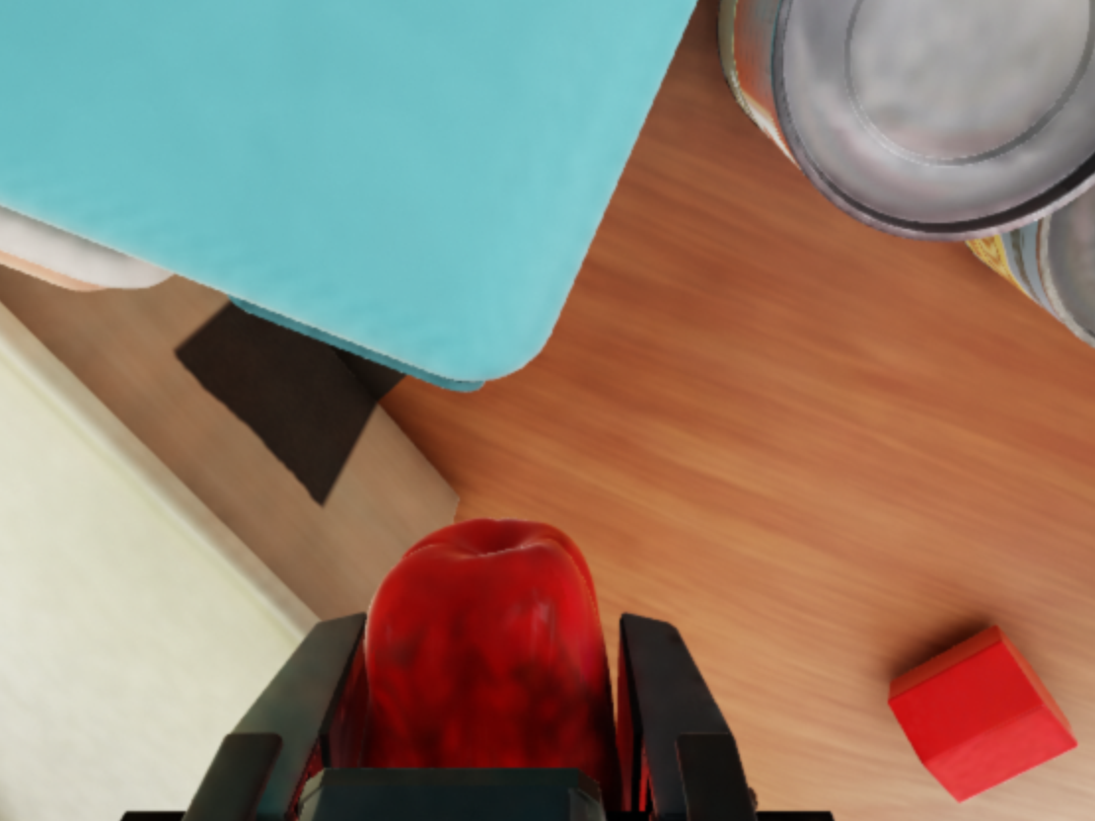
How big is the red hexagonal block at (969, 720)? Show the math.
Real span ≈ 4.6 cm
Opposite edges: (914, 751), (1041, 682)
Apparent span = √((1041 - 914)² + (751 - 682)²) = 145 px
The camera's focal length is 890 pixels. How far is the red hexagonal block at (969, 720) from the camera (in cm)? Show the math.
Depth = focal length × real span / apparent span = 890 × 4.6 / 145 = 28.2 cm
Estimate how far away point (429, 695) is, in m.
0.131
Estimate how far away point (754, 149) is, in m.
0.234
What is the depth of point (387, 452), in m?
0.259
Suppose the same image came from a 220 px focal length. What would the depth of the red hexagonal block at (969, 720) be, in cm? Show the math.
Depth = focal length × real span / apparent span = 220 × 4.6 / 145 = 7.0 cm
